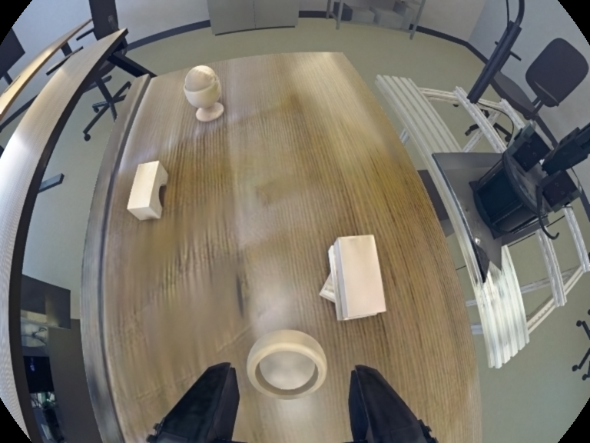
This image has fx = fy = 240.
Say the depth of the arch block at pixel (x=144, y=177). (in centimetres) No need to be exact. -> 22 cm.
Which is closest to the camera between the flat block at pixel (x=366, y=269) and the egg cup at pixel (x=210, y=111)? -> The flat block.
From where this photo was taken, how far away is the ring at pixel (x=253, y=360), in centimetres? No need to be exact. -> 10 cm.
What's the distance to the spot at pixel (x=363, y=397) from the camera position, in centimetres? No need to be exact. -> 7 cm.
